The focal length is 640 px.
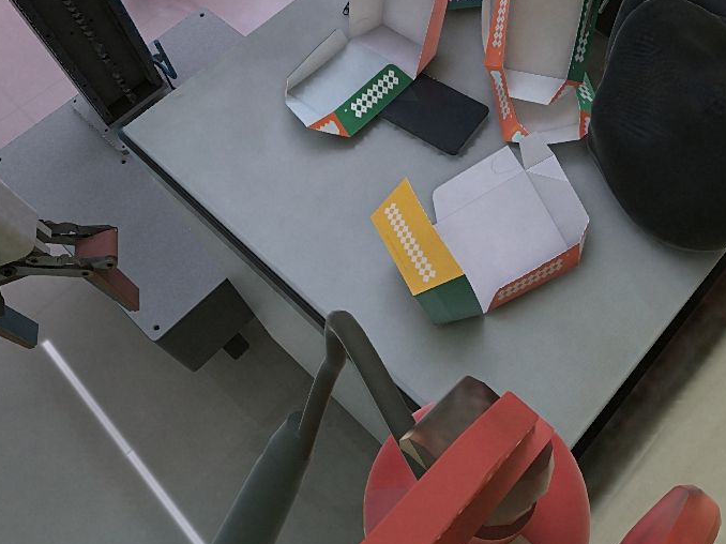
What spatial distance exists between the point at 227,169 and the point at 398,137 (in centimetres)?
19.1

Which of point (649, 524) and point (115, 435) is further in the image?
point (115, 435)

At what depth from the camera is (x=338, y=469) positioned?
1384mm

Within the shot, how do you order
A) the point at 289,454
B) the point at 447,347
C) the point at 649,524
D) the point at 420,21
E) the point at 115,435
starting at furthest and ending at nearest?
the point at 115,435 > the point at 420,21 > the point at 447,347 > the point at 289,454 > the point at 649,524

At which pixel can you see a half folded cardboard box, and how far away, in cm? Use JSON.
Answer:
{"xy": [498, 223], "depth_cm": 63.3}

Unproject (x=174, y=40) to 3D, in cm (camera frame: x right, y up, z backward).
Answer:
(-41.1, 50.8, -141.0)

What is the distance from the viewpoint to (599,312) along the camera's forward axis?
0.596 meters

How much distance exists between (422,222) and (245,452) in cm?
102.9

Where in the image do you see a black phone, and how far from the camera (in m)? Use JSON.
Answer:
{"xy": [429, 116], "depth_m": 0.698}

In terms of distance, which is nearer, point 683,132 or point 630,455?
point 683,132

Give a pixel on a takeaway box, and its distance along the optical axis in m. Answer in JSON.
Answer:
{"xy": [550, 46], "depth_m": 0.660}

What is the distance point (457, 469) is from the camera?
0.189 m

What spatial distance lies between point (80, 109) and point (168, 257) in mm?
404

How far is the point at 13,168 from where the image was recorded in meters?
1.307

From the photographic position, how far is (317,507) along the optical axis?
53.53 inches

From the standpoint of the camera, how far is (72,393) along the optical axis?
152.5 cm

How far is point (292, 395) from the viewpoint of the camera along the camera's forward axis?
4.792ft

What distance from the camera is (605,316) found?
0.594 metres

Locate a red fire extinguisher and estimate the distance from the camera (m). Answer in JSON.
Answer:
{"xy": [435, 494], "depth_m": 0.184}

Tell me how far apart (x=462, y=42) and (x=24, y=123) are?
1561mm

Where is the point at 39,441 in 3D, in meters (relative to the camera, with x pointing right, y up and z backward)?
(-0.703, -0.367, -1.488)
